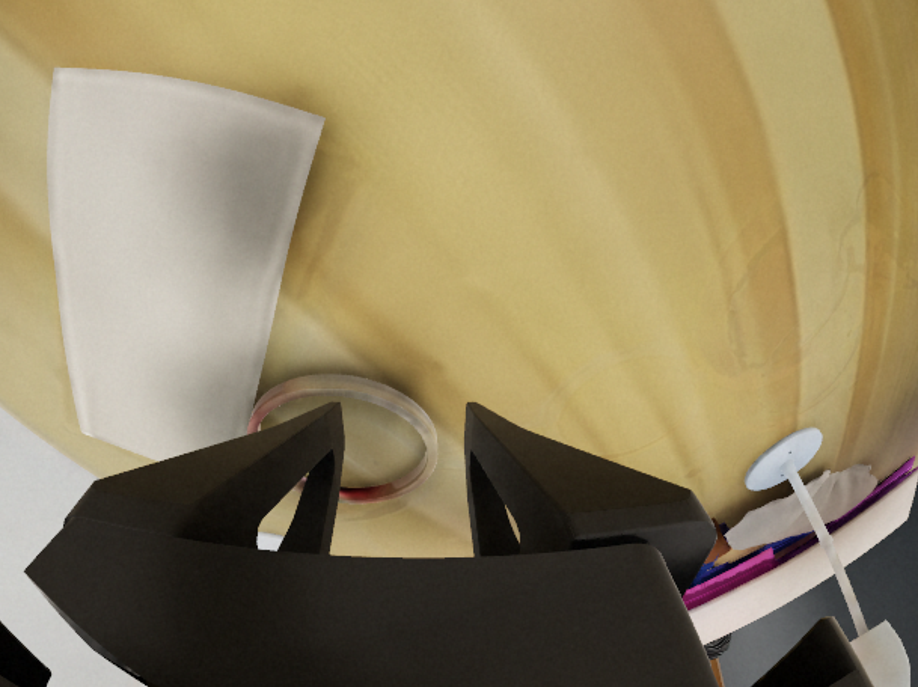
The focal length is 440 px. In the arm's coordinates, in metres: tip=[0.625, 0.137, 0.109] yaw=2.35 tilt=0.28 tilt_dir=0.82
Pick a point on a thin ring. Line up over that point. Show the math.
Thin ring: pixel (397, 404)
Spot straight below the gripper: (406, 337)
Error right in the picture: about -0.003 m
Error up in the picture: about -0.024 m
Picture right, in the arm's axes = (cos(yaw), sin(yaw)) = (cos(2.35), sin(2.35)) = (-0.703, 0.711)
Picture up, in the arm's axes = (-sin(yaw), cos(yaw)) = (-0.711, -0.703)
Move = error right * picture right + error up * picture up = -0.003 * (-0.703, 0.711) + (-0.024) * (-0.711, -0.703) = (0.019, 0.015) m
Goal = tip + move = (0.625, 0.137) + (0.019, 0.015) = (0.644, 0.152) m
Distance to move = sqrt(0.019^2 + 0.015^2) = 0.024 m
Already lined up (within 0.02 m)? 0.024 >= 0.02, so no
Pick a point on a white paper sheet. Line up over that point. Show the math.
White paper sheet: pixel (160, 299)
Spot straight below the gripper: (406, 337)
Error right in the picture: about -0.085 m
Error up in the picture: about 0.021 m
Picture right, in the arm's axes = (cos(yaw), sin(yaw)) = (cos(2.35), sin(2.35)) = (-0.703, 0.711)
Picture up, in the arm's axes = (-sin(yaw), cos(yaw)) = (-0.711, -0.703)
Move = error right * picture right + error up * picture up = -0.085 * (-0.703, 0.711) + 0.021 * (-0.711, -0.703) = (0.045, -0.075) m
Goal = tip + move = (0.625, 0.137) + (0.045, -0.075) = (0.670, 0.062) m
Distance to move = sqrt(0.045^2 + (-0.075)^2) = 0.087 m
Already lined up (within 0.02 m)? 0.087 >= 0.02, so no
